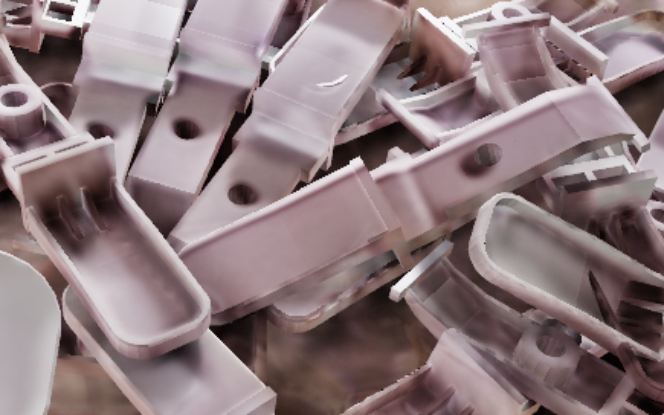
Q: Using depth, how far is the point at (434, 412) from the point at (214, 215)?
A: About 6.4 centimetres.
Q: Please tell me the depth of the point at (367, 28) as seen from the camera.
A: About 27.5 centimetres.
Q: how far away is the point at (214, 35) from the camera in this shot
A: About 27.0 centimetres.
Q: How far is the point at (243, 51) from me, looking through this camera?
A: About 26.8 centimetres.
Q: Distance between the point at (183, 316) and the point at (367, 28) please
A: About 9.9 centimetres.
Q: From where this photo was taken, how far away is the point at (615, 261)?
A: About 22.8 centimetres.
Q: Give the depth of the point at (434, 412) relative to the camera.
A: About 21.7 centimetres.
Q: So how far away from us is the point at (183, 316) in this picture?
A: About 21.0 centimetres.
